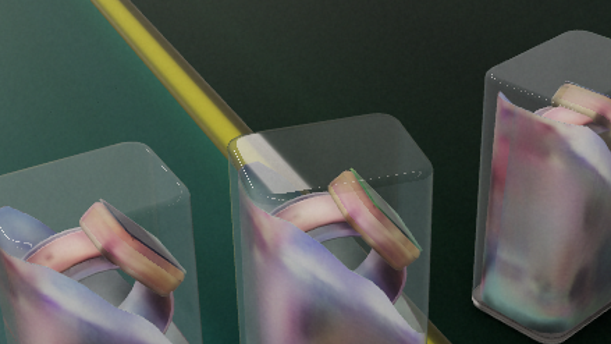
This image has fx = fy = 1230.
<question>Not the pixel distance, the real one: how far is the point at (92, 6) from the point at (22, 153)?</question>
<answer>227 mm</answer>
<question>distance from camera to the point at (92, 6)?</question>
<answer>944 mm</answer>
<question>How far does the point at (22, 153) lie from the point of view of this shot?</question>
<answer>749 mm</answer>
<question>What's the z-distance of the point at (434, 110) from the camera?</question>
<answer>793 mm</answer>
<question>Looking at this photo, is the point at (238, 6) or the point at (288, 123) farther from where the picture was taken?</question>
<answer>The point at (238, 6)</answer>
<question>depth from camera for the point at (450, 191)</question>
<answer>708 mm</answer>
<question>Estimate how far from the lens the point at (376, 106) is.</question>
<answer>800 mm</answer>
